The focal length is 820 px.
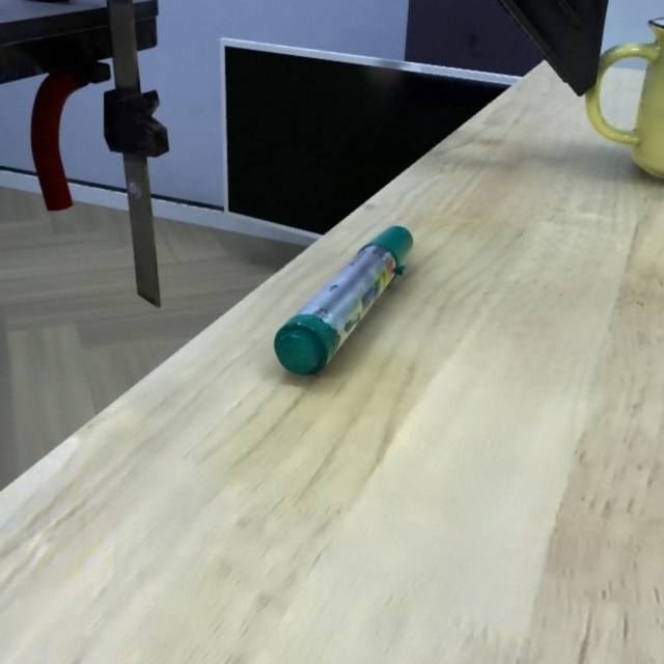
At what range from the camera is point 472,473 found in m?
0.231

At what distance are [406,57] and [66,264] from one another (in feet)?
3.255

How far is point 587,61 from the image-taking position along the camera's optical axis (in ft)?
1.553

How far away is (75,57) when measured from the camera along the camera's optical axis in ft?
1.776

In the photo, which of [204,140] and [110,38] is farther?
[204,140]

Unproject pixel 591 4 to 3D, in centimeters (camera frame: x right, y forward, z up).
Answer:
(14.6, 45.8, 18.4)

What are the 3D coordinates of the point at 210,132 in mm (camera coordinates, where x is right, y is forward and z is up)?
(-333, 2227, 545)

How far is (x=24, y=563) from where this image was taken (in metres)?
0.193

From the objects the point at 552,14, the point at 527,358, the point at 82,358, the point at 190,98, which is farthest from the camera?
the point at 190,98

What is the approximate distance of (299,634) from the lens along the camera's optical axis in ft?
0.583

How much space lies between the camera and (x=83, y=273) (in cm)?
204.5

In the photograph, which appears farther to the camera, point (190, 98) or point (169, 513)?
point (190, 98)

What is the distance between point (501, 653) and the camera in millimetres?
175

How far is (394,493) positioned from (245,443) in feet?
0.156

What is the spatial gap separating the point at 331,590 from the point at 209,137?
7.076 ft

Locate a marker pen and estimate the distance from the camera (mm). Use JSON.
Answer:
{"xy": [313, 329], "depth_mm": 265}

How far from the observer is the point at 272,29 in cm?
203.2

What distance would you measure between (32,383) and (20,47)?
1181 mm
